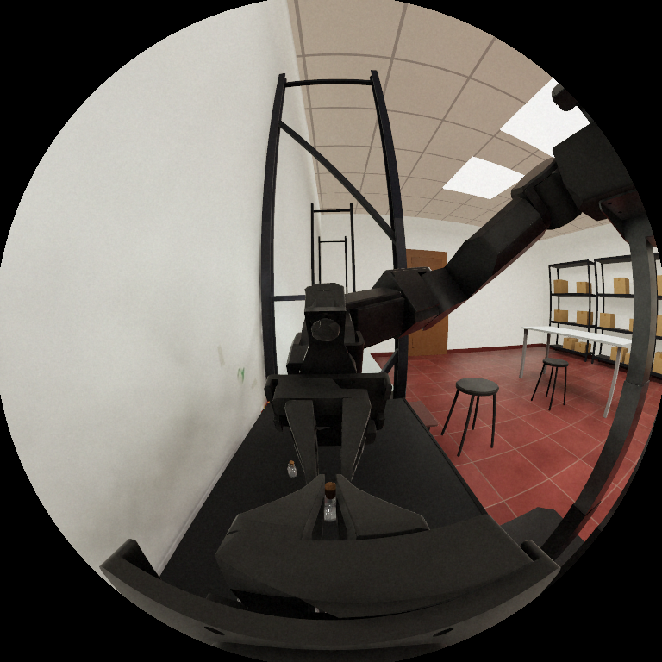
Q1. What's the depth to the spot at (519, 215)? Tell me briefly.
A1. In camera coordinates, the spot at (519, 215) has a depth of 27.8 cm.

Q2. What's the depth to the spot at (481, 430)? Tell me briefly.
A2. In camera coordinates, the spot at (481, 430) has a depth of 148.3 cm.

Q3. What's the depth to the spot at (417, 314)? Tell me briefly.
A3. In camera coordinates, the spot at (417, 314) has a depth of 35.6 cm.

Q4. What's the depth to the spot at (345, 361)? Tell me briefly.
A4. In camera coordinates, the spot at (345, 361) has a depth of 17.7 cm.

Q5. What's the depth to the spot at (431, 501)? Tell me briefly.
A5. In camera coordinates, the spot at (431, 501) has a depth of 24.6 cm.

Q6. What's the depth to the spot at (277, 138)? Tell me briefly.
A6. In camera coordinates, the spot at (277, 138) has a depth of 59.4 cm.

